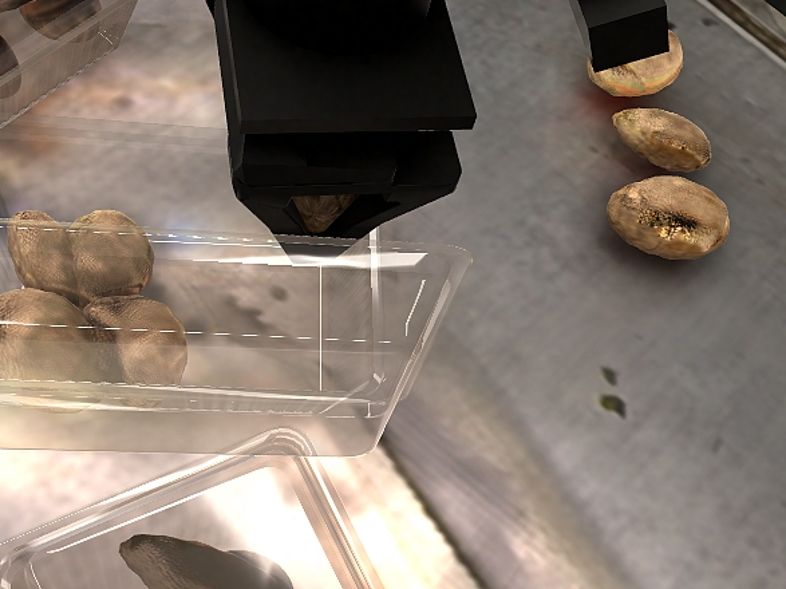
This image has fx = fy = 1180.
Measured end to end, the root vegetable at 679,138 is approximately 4.9 centimetres.
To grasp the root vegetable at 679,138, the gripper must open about 2.6 centimetres.
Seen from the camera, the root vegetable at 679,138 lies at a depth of 54.5 centimetres.
